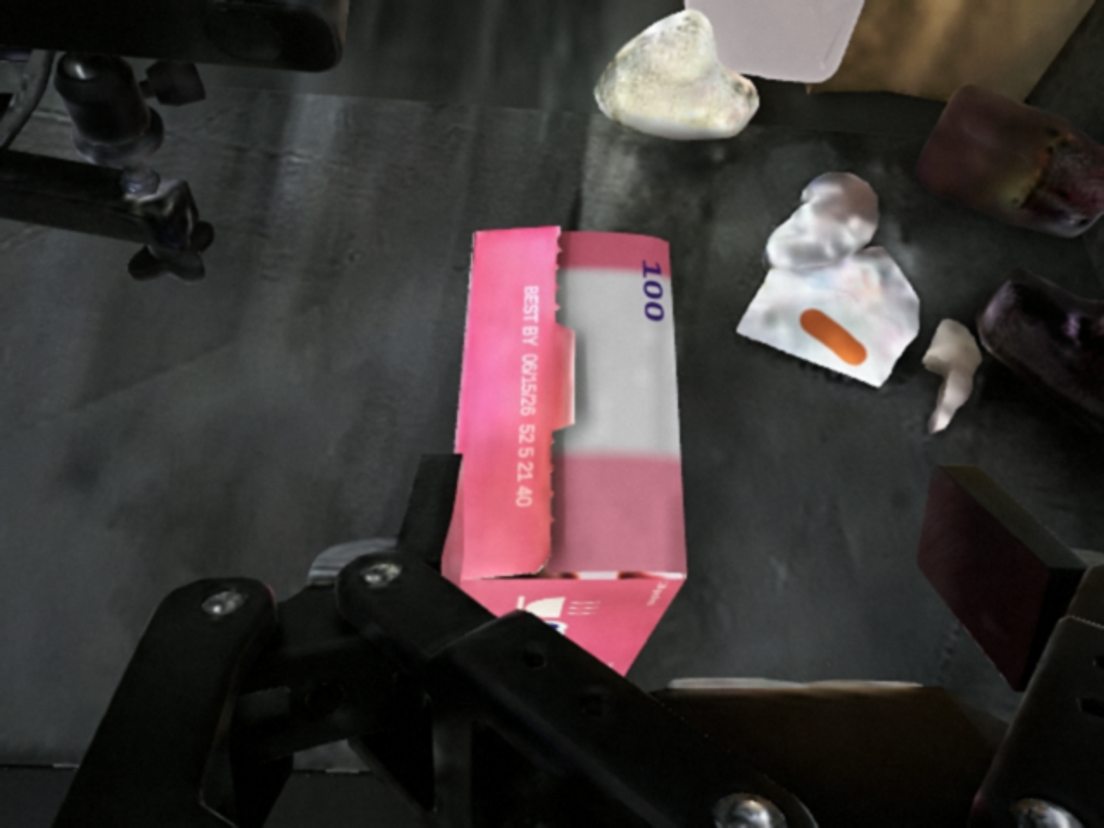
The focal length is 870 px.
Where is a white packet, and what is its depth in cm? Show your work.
Pixel: (818, 263)
Edges: (767, 244), (919, 301)
Apparent size = √((919 - 767)² + (301 - 244)²) = 162 px
Physical size ≈ 9.0 cm
Distance = focal length · physical size / apparent size = 870 · 9.0 / 162 = 48.3 cm
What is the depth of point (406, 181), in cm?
50.2
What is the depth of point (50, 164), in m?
0.336
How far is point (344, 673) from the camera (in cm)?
10.9
